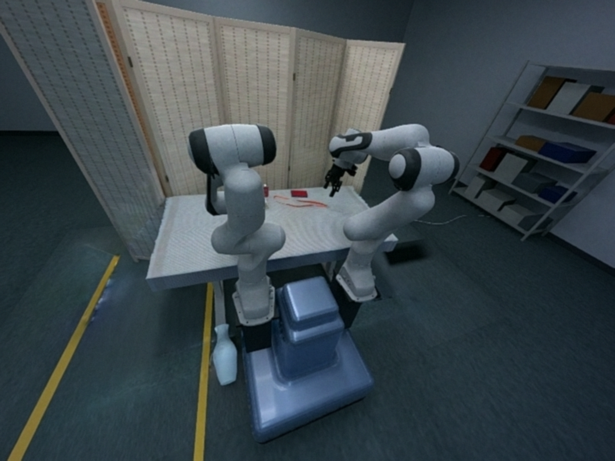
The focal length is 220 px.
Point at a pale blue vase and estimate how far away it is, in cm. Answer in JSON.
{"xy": [222, 354], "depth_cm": 132.1}
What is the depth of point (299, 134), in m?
1.726
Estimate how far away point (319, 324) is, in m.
0.968
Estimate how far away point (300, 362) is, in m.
1.059
